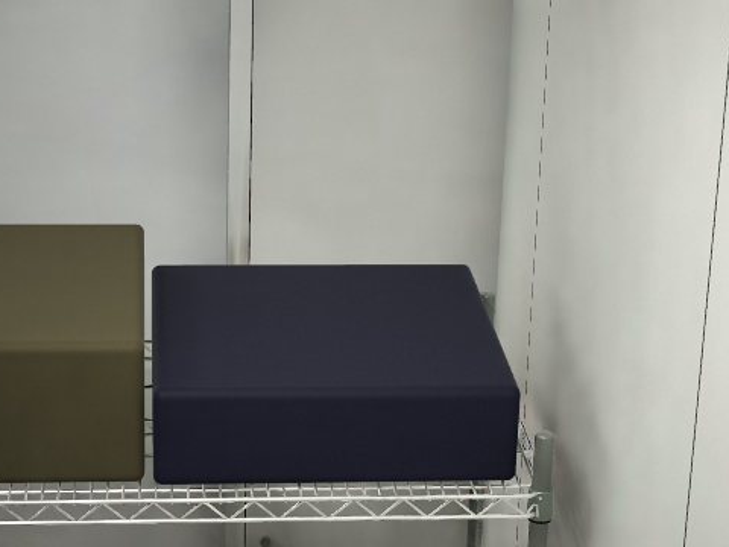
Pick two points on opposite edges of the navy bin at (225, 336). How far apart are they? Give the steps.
True size ≈ 45.6 cm
Opposite edges: (151, 374), (512, 374)
Size in the image = 512 − 151 = 361 px
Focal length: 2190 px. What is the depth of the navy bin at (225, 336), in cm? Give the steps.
Distance = focal length × true size / size in the image = 2190 × 45.6 / 361 = 276.6 cm
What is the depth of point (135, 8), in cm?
363.5
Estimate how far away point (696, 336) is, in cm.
224.0
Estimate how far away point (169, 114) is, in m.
3.700
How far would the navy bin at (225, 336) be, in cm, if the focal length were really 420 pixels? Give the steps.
Distance = focal length × true size / size in the image = 420 × 45.6 / 361 = 53.1 cm
